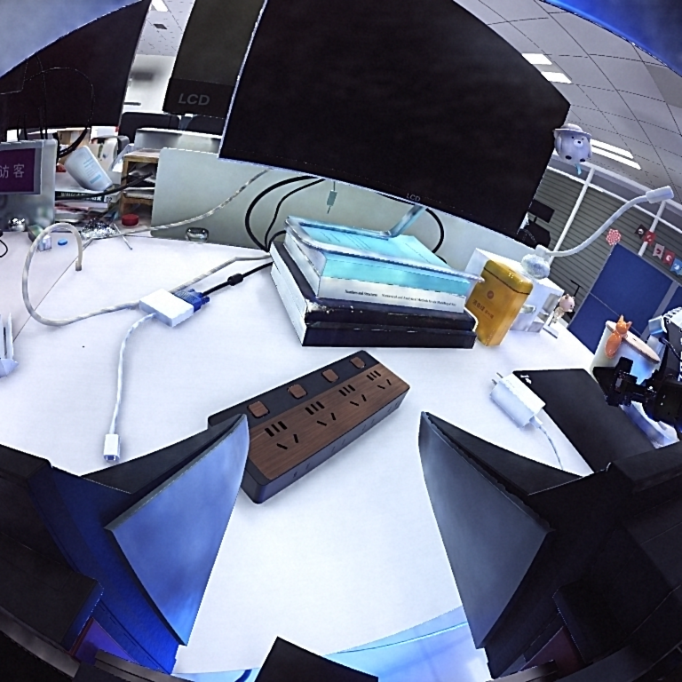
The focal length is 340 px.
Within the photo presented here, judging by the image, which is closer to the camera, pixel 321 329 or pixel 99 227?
pixel 321 329

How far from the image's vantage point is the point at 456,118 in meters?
0.371

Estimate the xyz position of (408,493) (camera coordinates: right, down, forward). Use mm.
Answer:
(57, 128, 260)

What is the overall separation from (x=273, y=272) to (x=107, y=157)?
64.4 centimetres

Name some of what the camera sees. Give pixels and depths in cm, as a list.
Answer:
- turquoise book [392,272]: 42.3 cm
- black monitor [451,107]: 35.7 cm
- dark book [338,334]: 39.6 cm
- wooden mug lid [653,357]: 30.7 cm
- toy animal [568,301]: 69.3 cm
- white book [361,288]: 41.4 cm

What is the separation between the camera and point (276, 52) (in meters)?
0.255

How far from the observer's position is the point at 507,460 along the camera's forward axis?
0.199ft

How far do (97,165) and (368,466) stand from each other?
26.49 inches

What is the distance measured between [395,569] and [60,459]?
0.841ft

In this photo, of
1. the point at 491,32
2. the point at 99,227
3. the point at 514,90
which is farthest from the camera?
the point at 99,227

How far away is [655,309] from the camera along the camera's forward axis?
46.01 inches

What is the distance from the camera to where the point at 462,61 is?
1.035ft

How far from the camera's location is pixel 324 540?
206 millimetres

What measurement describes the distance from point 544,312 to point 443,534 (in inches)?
30.36

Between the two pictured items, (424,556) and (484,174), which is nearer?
(424,556)

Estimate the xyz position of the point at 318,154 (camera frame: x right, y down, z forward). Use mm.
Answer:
(-26, -216, 348)

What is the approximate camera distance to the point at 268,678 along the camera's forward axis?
0.017 metres

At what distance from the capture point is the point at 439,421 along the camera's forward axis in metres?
0.090
